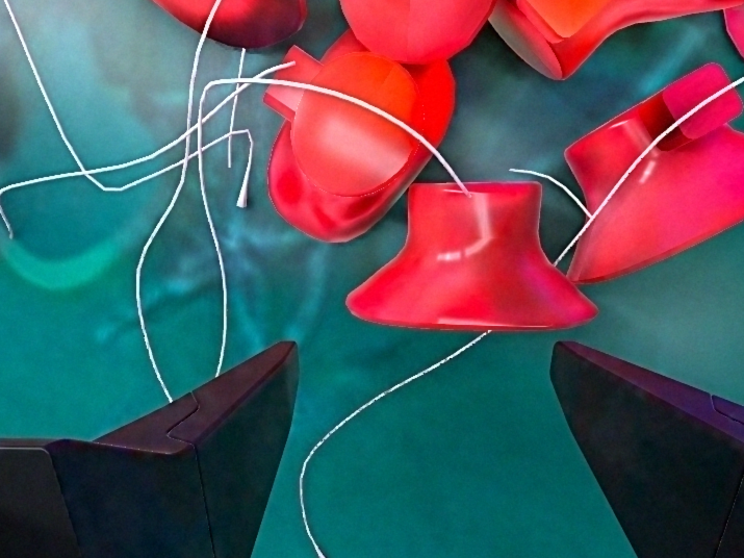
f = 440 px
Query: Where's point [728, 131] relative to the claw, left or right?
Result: right
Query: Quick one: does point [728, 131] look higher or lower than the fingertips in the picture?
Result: higher
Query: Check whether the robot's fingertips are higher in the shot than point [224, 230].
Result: no
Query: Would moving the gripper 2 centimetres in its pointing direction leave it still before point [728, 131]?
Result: yes
